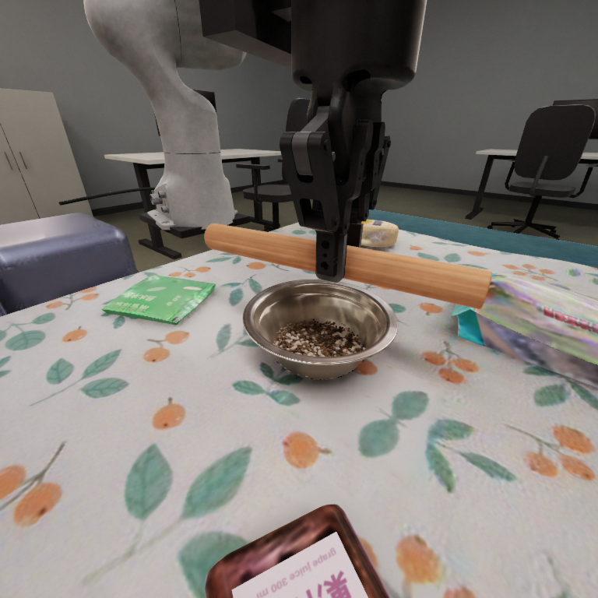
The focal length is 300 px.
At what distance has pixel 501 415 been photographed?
0.730 ft

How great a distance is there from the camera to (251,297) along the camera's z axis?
1.239 ft

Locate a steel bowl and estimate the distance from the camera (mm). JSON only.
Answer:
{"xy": [256, 321], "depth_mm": 263}

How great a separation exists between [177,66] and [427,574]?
0.725 m

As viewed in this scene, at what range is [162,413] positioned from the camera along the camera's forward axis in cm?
22.1

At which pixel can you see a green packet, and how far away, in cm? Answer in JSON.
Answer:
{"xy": [180, 299], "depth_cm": 35.0}

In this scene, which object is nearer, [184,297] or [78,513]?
[78,513]

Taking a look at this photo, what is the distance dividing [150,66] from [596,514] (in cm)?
71.8

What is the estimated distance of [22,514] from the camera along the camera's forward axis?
16.3 centimetres

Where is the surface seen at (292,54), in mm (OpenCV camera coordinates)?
(-4, -143, 174)

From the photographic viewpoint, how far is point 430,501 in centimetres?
17.0

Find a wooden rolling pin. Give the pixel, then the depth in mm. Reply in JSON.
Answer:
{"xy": [437, 286], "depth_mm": 198}

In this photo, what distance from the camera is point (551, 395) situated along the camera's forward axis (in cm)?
24.0

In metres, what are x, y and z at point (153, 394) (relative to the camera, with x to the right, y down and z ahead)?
(-0.116, 0.076, 0.237)

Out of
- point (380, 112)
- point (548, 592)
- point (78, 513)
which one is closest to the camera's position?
point (548, 592)

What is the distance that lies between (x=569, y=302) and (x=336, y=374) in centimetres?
22.4

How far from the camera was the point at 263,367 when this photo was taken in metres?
0.264

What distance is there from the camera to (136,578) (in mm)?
139

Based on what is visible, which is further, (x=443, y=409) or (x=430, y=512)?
(x=443, y=409)

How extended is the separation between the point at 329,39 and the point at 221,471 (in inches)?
9.77
